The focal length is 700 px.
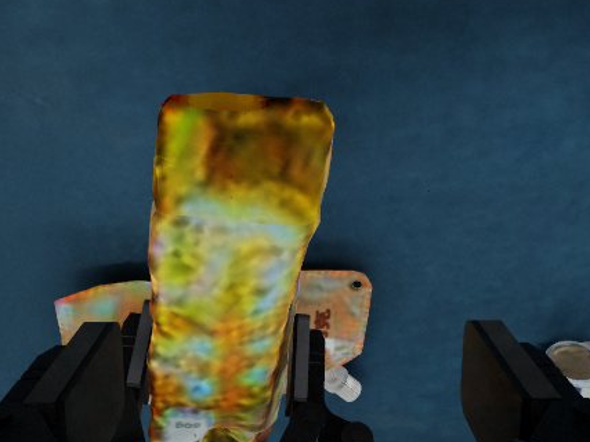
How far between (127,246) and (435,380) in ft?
0.736

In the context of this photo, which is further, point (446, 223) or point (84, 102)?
point (446, 223)

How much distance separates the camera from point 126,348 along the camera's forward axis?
0.278m

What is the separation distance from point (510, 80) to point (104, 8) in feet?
0.637

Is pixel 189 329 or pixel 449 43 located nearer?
pixel 189 329

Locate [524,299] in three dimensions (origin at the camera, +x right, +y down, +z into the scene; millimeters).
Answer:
(140, 48, 428)

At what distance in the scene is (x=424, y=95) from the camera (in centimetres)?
34.3

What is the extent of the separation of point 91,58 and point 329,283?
0.579 feet

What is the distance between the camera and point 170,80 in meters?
0.338

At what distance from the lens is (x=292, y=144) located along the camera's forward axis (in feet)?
0.755

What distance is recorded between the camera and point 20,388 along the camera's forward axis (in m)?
0.127

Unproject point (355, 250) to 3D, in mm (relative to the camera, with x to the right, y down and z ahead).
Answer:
(35, 17, 404)

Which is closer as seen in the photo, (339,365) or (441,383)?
(339,365)

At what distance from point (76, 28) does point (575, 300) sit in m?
0.323

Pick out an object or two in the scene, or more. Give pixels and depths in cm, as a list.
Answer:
- yellow snack package [236,347]: 25.5 cm

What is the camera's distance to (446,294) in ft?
1.398

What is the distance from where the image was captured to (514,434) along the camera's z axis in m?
0.118

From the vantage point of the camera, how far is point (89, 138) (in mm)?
358
